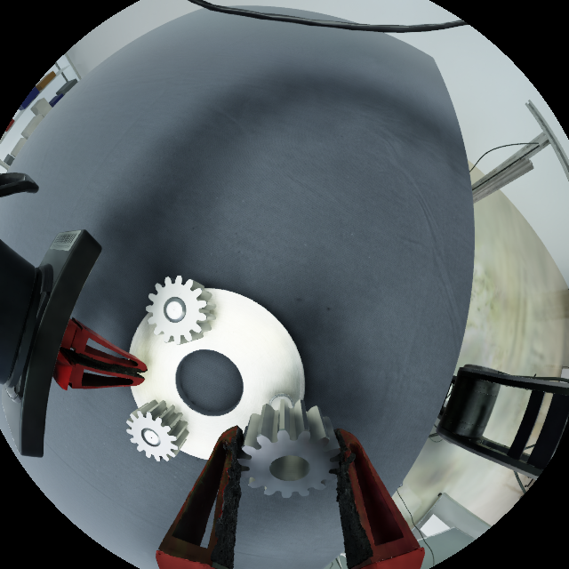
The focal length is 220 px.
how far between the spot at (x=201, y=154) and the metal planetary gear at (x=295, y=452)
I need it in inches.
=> 9.1 inches
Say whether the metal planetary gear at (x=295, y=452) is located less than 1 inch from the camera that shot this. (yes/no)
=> no
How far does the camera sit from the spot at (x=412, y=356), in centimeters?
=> 16.0 centimeters
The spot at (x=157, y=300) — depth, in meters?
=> 0.119 meters
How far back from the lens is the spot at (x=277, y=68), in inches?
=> 8.2 inches
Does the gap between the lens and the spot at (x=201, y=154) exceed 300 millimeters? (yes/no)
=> no
